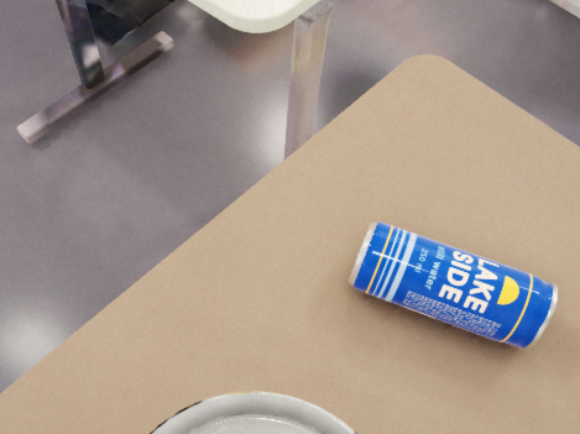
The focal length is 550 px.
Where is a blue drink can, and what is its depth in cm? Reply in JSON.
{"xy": [515, 294], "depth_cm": 37.0}
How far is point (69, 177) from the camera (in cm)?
154.8
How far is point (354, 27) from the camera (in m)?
1.767
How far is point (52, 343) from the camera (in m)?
1.354
